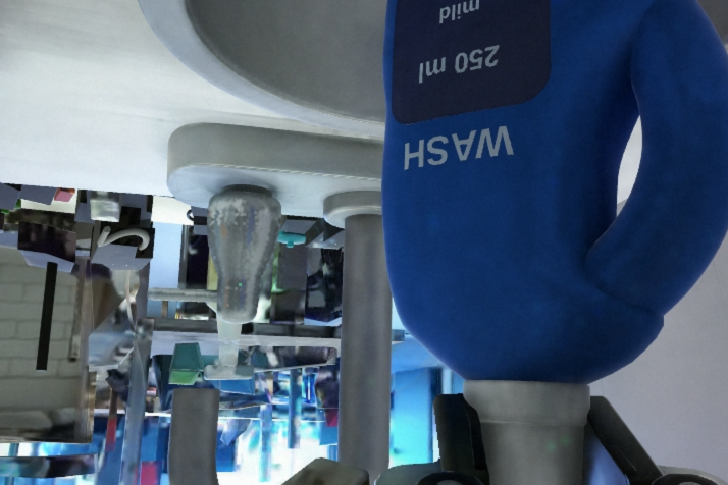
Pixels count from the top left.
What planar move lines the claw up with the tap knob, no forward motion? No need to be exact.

0.07 meters to the left / 0.02 meters up

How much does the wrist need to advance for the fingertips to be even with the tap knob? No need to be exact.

approx. 0.13 meters

